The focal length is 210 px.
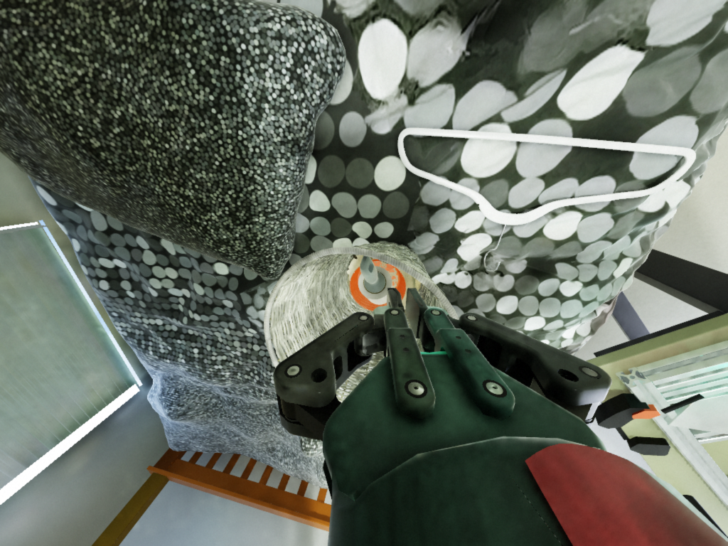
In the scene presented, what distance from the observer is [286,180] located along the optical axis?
37.9 centimetres

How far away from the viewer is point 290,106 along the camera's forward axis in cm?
32.3

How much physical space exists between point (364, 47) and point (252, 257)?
1.351 feet

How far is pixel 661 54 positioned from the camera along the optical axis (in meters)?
0.28

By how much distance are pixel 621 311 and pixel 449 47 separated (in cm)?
139.2

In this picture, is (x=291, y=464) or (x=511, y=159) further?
(x=291, y=464)

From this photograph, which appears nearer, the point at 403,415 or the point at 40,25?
the point at 403,415

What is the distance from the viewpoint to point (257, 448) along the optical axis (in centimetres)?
105.8

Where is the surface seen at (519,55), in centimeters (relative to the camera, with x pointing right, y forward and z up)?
(21.9, 30.3, 30.8)

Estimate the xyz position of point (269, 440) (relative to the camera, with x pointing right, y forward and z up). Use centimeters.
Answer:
(-44.2, 101.0, -78.6)

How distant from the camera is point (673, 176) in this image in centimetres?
33.0

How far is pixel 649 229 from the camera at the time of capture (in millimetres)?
417

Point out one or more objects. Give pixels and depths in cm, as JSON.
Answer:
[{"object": "white clothes hanger", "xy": [640, 147], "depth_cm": 32.3}, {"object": "utensil", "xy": [372, 278], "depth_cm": 30.7}]

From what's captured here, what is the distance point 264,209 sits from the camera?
396mm

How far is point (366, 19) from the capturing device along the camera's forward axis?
31.3 cm

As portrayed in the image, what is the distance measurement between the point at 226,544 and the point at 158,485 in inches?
16.79

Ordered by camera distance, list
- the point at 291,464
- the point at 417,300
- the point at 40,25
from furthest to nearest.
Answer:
1. the point at 291,464
2. the point at 40,25
3. the point at 417,300

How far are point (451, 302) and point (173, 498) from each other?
1768 millimetres
